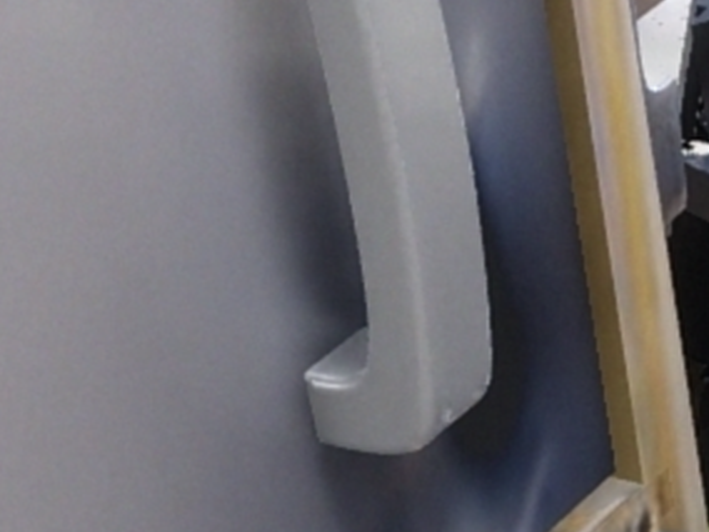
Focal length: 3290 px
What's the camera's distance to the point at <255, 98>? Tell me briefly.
Roughly 56.9 cm.

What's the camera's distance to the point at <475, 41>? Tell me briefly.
Roughly 61.7 cm.

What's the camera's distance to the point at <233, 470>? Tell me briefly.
Roughly 57.9 cm.

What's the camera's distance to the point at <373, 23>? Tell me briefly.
Roughly 54.0 cm.

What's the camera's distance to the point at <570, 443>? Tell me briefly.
Roughly 66.2 cm.

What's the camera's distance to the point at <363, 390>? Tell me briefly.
Roughly 58.1 cm.

